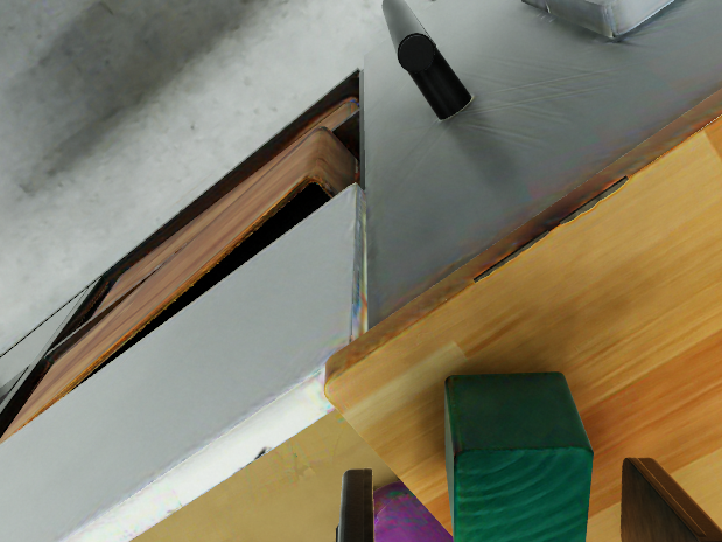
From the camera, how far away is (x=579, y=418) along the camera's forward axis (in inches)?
6.54

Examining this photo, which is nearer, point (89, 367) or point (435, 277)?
point (435, 277)

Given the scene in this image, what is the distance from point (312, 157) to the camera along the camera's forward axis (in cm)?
44.2

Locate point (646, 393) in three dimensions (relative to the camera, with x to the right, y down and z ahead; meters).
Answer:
(0.070, 0.030, 0.186)

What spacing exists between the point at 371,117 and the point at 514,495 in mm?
294

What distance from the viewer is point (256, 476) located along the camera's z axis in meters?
0.317

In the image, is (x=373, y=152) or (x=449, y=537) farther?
(x=373, y=152)

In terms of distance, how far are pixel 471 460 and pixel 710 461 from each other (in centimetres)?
7.6

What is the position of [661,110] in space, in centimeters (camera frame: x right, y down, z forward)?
(7.7, -4.1, 19.4)

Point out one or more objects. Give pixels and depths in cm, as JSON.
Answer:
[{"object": "green block", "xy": [516, 473], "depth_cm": 16.0}]

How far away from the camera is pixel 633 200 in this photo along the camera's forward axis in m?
0.165

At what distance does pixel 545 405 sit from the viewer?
0.558ft

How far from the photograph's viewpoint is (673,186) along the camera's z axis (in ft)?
0.538

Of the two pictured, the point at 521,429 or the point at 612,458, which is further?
the point at 612,458

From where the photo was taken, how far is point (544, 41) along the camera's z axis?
31.7 centimetres

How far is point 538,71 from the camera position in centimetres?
28.8

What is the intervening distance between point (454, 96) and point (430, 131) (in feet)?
0.057
